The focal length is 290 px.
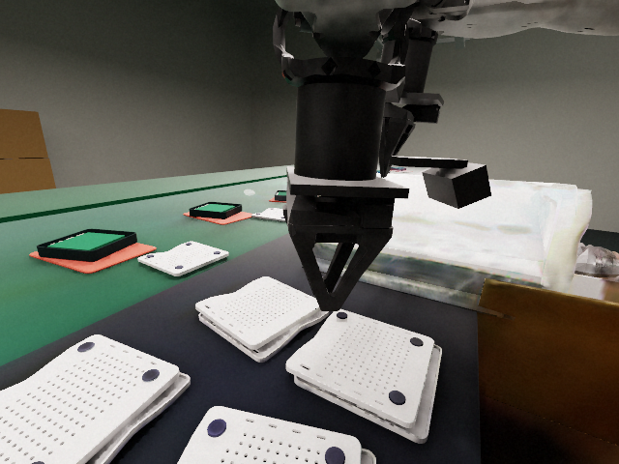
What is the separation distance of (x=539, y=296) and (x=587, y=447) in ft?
0.74

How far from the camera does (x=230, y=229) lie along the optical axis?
658 mm

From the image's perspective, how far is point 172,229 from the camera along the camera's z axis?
64.3cm

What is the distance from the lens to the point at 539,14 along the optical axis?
0.32 metres

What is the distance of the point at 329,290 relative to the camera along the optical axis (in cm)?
24.2

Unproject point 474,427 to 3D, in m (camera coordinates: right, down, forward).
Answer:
(0.114, 0.135, 0.200)

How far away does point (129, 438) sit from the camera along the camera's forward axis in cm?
17.7

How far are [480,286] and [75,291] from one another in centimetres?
51.2

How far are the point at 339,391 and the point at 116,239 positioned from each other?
0.49m

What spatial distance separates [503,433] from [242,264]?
43.8 cm

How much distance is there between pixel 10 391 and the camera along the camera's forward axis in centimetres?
20.2

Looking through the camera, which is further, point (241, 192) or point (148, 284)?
point (241, 192)

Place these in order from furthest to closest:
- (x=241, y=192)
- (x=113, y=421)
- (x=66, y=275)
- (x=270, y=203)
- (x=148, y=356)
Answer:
(x=241, y=192) → (x=270, y=203) → (x=66, y=275) → (x=148, y=356) → (x=113, y=421)

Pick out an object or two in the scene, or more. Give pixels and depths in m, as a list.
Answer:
- white tv box cover (271, 314): 0.300 m
- black box (97, 250): 0.453 m
- white plate (338, 350): 0.251 m

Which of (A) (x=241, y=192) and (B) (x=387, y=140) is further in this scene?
(A) (x=241, y=192)

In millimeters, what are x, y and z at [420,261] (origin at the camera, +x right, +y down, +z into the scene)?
(145, 38, 378)

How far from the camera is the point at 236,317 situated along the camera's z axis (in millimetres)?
292

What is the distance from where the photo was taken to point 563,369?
0.33 m
